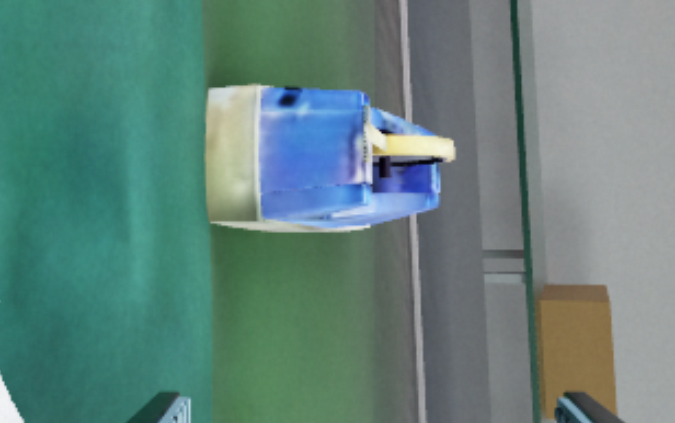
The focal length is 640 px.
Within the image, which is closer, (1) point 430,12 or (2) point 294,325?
(2) point 294,325

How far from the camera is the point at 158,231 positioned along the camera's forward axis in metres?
0.313

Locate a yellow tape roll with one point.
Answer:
(424,150)

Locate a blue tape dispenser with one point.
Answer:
(321,139)

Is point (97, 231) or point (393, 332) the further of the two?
point (393, 332)

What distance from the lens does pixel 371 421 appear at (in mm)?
618

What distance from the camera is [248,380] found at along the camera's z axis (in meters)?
0.400

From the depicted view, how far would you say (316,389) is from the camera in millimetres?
498

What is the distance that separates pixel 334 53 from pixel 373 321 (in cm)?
25.8

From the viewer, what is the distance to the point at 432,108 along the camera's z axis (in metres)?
0.915

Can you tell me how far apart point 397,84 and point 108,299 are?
52.0cm

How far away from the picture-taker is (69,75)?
257 millimetres

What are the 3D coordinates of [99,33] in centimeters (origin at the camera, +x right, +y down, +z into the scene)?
(-10.3, -7.7, 27.3)

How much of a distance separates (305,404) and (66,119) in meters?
0.294

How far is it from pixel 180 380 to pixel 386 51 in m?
0.469

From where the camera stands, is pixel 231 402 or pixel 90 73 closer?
pixel 90 73

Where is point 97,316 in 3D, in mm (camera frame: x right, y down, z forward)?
(-99, 43, 275)

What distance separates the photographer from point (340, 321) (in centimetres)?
54.8

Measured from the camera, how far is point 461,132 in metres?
1.133
